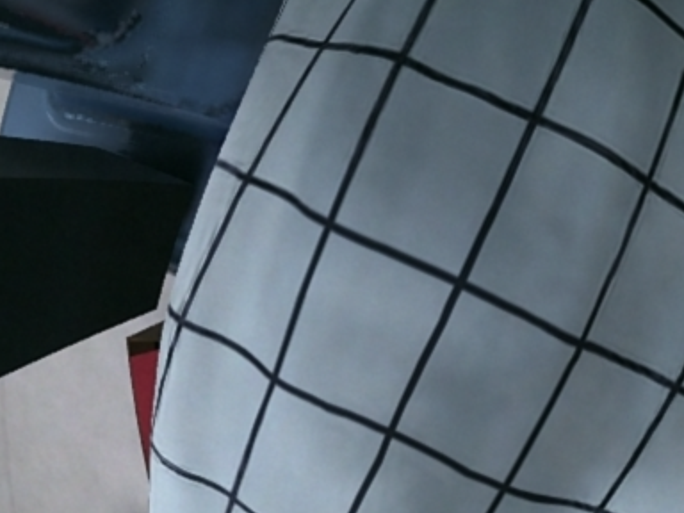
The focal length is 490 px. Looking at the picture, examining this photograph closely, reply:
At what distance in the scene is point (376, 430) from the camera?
13.5 centimetres

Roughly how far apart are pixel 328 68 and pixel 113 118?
18.59 inches

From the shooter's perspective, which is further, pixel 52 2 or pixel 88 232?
pixel 88 232

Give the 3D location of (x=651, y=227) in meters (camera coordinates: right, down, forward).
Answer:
(0.083, -0.010, 0.115)

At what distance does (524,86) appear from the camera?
0.390 feet

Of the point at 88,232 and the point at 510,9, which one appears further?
the point at 88,232

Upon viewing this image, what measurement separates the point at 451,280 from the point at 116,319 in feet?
1.308

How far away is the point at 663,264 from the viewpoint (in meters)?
0.116

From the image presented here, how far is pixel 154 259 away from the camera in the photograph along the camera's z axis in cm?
47.2

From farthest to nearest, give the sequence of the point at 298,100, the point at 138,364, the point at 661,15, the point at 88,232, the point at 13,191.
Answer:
the point at 138,364
the point at 88,232
the point at 13,191
the point at 298,100
the point at 661,15

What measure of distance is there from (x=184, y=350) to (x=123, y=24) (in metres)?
0.248

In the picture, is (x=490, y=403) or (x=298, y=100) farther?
(x=298, y=100)

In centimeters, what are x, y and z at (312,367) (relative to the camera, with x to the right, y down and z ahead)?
(-0.9, 3.1, 13.6)

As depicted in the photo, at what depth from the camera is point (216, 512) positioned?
0.494ft

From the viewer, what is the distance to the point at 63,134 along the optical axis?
546 mm

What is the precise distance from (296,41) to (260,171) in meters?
0.048

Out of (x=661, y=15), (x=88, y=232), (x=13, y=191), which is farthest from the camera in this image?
(x=88, y=232)

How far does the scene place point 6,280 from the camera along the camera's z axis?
0.896ft

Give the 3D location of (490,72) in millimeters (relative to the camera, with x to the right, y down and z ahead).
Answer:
(37, -50, 120)

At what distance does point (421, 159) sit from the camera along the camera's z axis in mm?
125

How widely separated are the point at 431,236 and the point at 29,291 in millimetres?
301

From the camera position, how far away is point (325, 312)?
134 mm

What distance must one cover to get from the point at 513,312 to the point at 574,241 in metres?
0.025
